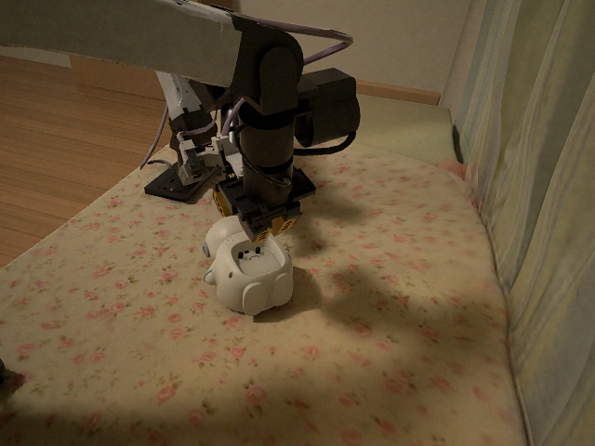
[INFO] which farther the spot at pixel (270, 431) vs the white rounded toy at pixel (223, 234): the white rounded toy at pixel (223, 234)
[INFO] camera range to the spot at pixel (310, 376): 50.4 centimeters
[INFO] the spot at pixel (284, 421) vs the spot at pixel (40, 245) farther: the spot at pixel (40, 245)
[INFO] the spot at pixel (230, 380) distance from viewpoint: 49.3 centimeters
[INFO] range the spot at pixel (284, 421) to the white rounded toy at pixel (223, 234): 28.6 centimeters
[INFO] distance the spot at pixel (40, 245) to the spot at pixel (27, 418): 34.1 centimeters
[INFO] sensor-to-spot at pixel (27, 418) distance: 43.6 centimeters
